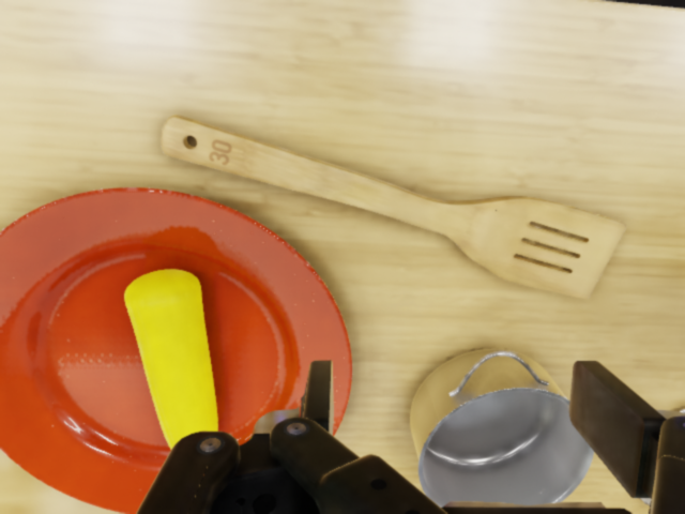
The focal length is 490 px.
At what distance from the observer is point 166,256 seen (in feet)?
1.039

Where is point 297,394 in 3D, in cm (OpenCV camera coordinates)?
(-3.2, 9.8, 35.2)

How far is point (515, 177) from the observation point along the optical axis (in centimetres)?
31.5

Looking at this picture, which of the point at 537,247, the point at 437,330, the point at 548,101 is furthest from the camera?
the point at 437,330

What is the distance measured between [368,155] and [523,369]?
0.179m

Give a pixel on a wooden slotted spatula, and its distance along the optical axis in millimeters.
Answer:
[481,237], 319 millimeters

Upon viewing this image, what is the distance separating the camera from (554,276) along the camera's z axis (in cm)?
33.8

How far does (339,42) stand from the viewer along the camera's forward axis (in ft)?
0.914

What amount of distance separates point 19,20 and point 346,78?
0.179 meters

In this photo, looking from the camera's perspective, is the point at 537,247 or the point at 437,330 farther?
the point at 437,330

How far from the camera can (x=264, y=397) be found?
0.363 meters

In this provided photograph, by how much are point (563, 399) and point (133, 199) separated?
0.957 feet

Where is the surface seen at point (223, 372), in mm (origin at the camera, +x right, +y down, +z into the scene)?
(-86, 82, 353)

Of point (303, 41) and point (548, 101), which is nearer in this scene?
point (303, 41)

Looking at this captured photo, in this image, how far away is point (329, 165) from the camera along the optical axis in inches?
11.62

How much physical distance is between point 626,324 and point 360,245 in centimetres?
20.9

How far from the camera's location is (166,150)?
0.941ft

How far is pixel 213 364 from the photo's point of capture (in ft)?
1.148
